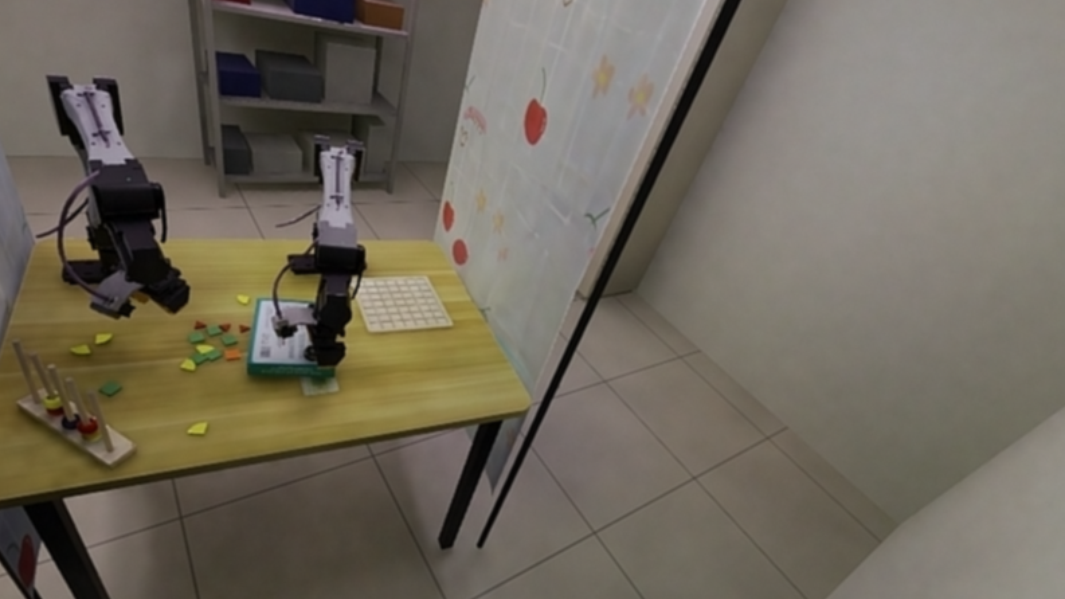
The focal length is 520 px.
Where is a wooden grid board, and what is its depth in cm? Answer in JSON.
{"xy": [421, 312], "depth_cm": 136.6}
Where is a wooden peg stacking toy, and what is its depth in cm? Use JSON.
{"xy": [110, 450], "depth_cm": 84.7}
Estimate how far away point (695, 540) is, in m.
1.96
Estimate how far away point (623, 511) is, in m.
1.98
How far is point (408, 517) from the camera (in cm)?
172.5
